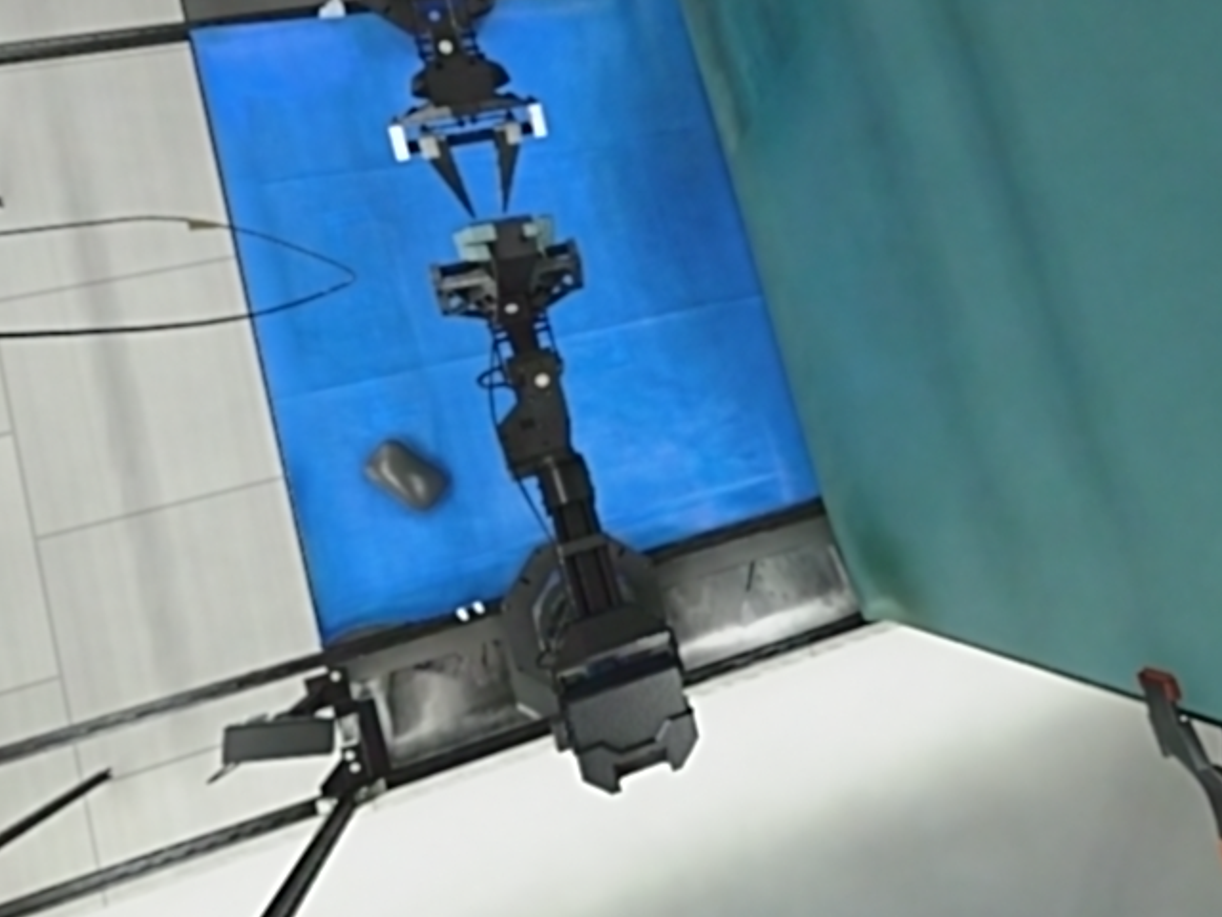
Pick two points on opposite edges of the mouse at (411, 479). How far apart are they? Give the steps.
True span ≈ 10.4 cm
Edges: (373, 451), (438, 498)
Span in pixels = √((438 - 373)² + (498 - 451)²) = 80 px
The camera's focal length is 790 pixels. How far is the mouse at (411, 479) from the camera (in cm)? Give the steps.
Depth = focal length × true span / span in pixels = 790 × 10.4 / 80 = 102.7 cm
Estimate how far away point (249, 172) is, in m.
1.081
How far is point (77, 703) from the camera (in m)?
1.569
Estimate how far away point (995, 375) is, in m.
0.746
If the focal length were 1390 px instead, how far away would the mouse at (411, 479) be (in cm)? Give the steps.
Depth = focal length × true span / span in pixels = 1390 × 10.4 / 80 = 180.7 cm
